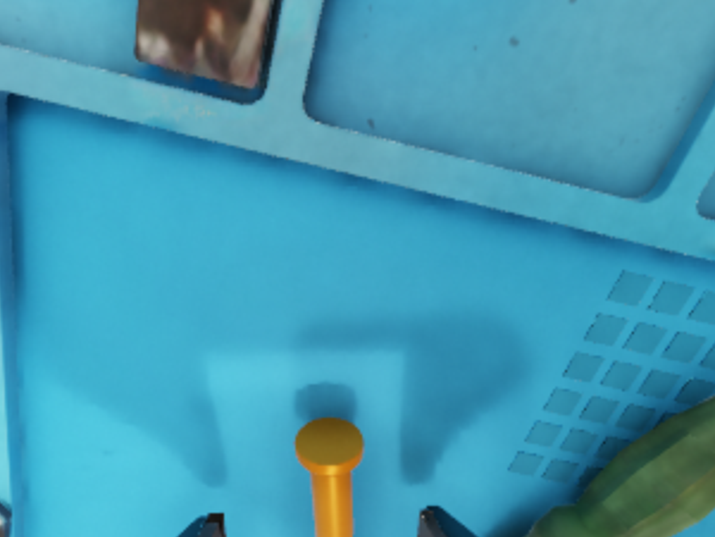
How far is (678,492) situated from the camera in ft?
0.27

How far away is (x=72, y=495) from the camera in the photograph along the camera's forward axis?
0.289 ft

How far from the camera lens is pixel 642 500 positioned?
0.09 metres

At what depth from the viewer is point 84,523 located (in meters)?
0.09

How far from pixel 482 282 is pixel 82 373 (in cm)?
7.8

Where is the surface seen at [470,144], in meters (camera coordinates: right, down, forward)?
(0.016, -0.018, 0.073)

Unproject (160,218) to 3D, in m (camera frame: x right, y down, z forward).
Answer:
(-0.034, -0.008, 0.070)

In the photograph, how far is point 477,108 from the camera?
0.07m

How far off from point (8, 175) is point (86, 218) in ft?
0.04

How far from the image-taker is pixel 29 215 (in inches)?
2.66

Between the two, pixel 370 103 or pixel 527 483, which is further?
pixel 527 483

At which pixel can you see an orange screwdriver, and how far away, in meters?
(334, 447), 0.079 meters

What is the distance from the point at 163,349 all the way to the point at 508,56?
7.4 centimetres

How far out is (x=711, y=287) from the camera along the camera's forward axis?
0.09 m

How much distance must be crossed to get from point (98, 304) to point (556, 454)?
0.317 ft

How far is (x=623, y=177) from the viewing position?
0.254 ft
